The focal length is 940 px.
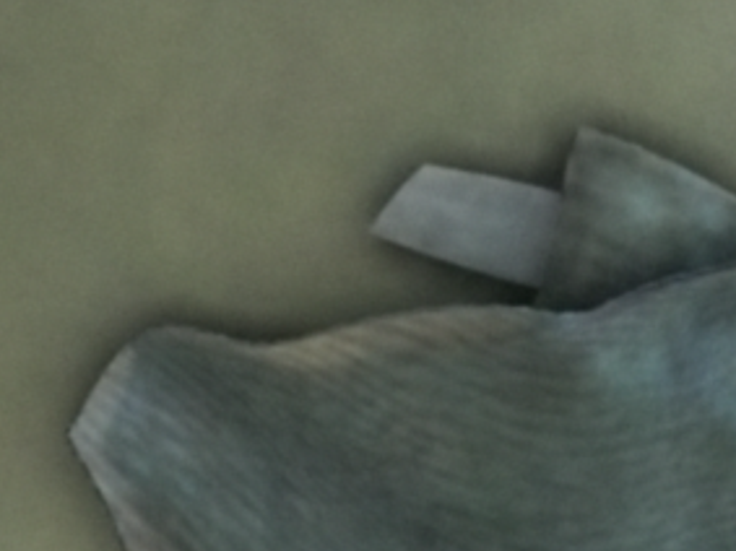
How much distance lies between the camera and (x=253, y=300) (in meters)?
0.24

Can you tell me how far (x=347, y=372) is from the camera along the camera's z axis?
0.749ft

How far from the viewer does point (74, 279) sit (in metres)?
0.24

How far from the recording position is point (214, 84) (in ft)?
0.75

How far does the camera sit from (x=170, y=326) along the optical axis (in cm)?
23.6

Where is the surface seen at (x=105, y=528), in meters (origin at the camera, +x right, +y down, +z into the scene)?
(-0.071, 0.069, 0.259)

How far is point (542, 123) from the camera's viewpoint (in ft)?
0.75

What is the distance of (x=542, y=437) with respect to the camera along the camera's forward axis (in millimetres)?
220

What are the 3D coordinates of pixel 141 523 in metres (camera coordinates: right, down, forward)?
(-0.056, 0.062, 0.237)

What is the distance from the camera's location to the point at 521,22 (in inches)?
8.84

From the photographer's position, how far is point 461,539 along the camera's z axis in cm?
23.4

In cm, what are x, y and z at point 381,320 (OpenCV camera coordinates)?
(0.4, 1.1, 21.9)
